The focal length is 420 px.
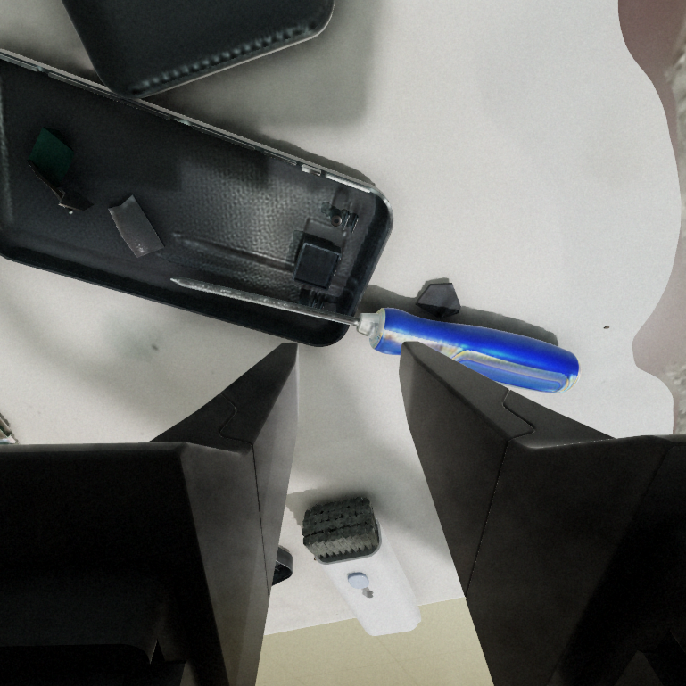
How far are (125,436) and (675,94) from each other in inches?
10.63

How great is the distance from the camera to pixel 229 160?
147 mm

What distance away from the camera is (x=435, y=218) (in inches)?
6.45

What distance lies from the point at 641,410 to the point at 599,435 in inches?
7.85

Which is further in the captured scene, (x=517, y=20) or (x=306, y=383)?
(x=306, y=383)

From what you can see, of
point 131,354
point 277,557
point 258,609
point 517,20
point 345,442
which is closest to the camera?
point 258,609

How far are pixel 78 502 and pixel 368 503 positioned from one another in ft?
0.751

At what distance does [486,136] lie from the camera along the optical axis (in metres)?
0.149

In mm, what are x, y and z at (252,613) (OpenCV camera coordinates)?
(-14, 41, 62)

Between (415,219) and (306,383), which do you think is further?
(306,383)

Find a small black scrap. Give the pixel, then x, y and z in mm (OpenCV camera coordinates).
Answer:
(436, 303), at (38, -16, 181)

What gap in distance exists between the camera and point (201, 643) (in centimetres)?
4.7

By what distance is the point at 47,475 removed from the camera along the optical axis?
0.034 m

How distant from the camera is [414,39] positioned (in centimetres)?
13.3

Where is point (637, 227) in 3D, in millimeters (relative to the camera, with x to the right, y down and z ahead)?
(111, -43, 170)

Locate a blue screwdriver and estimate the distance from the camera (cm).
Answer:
(535, 359), 17.8 cm

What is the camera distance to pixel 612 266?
17.8 centimetres

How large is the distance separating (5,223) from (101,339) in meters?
0.057

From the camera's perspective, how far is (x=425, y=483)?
0.250 m
